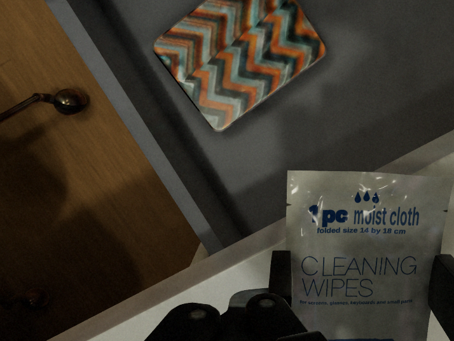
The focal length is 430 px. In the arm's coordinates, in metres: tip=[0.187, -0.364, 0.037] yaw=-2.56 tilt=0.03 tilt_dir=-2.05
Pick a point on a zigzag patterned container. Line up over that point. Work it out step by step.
Zigzag patterned container: pixel (257, 61)
Where the gripper would land: (341, 231)
Gap right in the image ≈ -0.046 m
Gap up in the image ≈ 0.084 m
Image right, in the arm's axes = (cos(yaw), sin(yaw)) = (cos(-2.56), sin(-2.56)) = (-0.836, -0.549)
Image up, in the arm's axes = (-sin(yaw), cos(yaw)) = (0.549, -0.836)
Move = gap right · image right + gap up · image up = -0.046 · (-0.836, -0.549) + 0.084 · (0.549, -0.836) = (0.085, -0.045) m
Goal = tip + move = (0.187, -0.364) + (0.085, -0.045) = (0.272, -0.409) m
Distance to move = √(0.085² + (-0.045)²) = 0.096 m
Lined up to begin with (within 0.02 m)? 0.096 ≥ 0.02, so no
